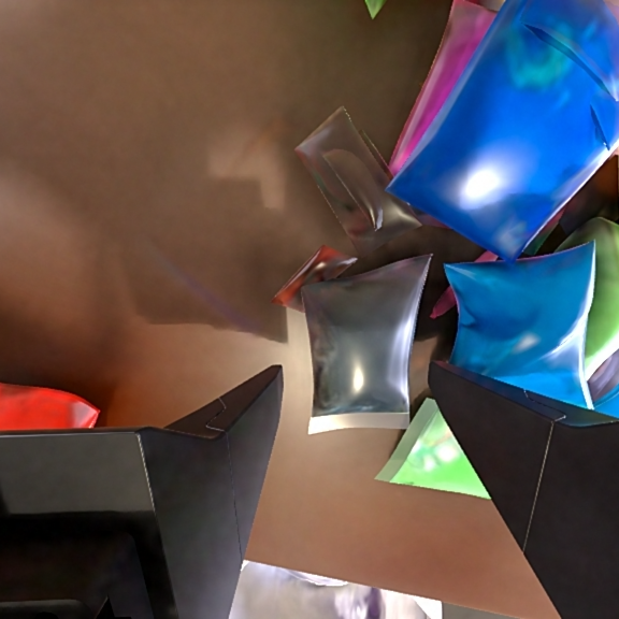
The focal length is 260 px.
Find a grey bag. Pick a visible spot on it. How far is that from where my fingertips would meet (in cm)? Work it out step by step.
Where the fingertips would meet: at (356, 377), depth ≈ 10.8 cm
Grey bag: at (354, 368), depth ≈ 10.4 cm
Ahead = object depth - fingertip depth = 10.4 - 10.8 = -0.4 cm
Right of the fingertips ≈ -0.1 cm
Down from the fingertips ≈ -0.4 cm
Distance = √(ahead² + right² + down²) = √((-0.4)² + (-0.1)² + (-0.4)²) = 0.6 cm
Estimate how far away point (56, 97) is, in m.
0.10
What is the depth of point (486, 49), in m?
0.07
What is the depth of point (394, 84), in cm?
9.9
